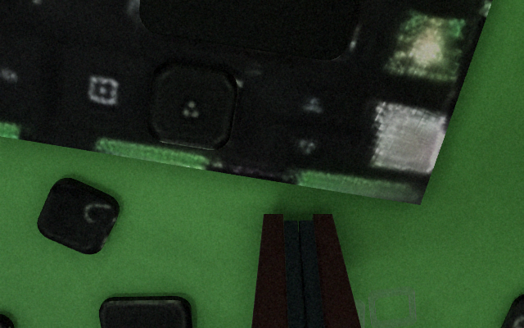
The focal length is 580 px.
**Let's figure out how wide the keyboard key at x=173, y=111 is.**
1.7 centimetres

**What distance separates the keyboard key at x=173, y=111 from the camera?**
11.5 centimetres

